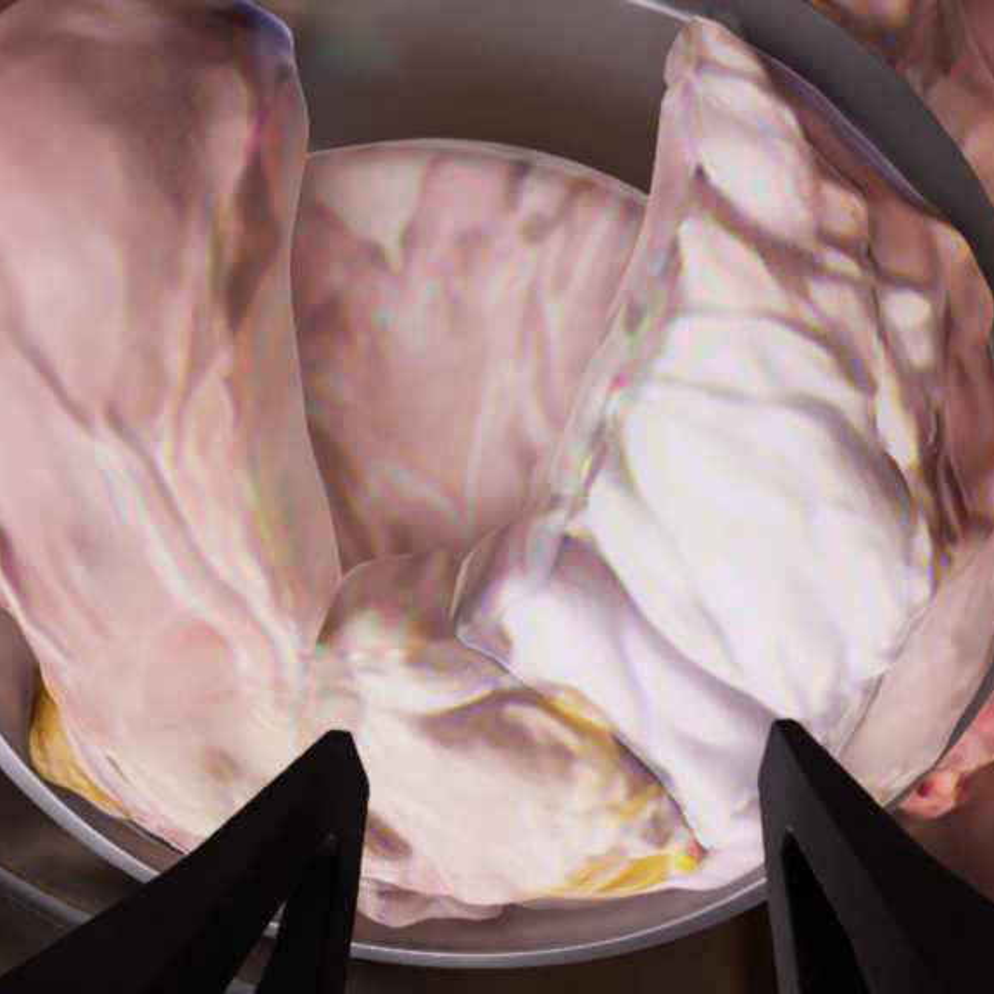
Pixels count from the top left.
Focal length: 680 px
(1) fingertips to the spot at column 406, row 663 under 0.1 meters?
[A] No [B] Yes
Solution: B
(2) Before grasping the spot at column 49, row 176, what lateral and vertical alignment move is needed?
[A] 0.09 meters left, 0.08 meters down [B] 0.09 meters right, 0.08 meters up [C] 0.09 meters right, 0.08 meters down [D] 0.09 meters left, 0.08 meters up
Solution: D
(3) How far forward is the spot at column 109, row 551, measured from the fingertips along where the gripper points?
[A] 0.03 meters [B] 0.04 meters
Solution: A
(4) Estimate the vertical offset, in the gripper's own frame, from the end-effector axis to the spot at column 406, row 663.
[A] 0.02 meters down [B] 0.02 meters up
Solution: A
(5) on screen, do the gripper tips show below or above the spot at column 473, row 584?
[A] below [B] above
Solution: A
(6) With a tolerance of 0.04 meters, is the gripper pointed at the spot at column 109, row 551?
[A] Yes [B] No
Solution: B
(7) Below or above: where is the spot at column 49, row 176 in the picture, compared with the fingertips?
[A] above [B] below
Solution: A
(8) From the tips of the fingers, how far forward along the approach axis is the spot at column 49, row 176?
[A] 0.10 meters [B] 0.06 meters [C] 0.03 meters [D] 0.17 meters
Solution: C
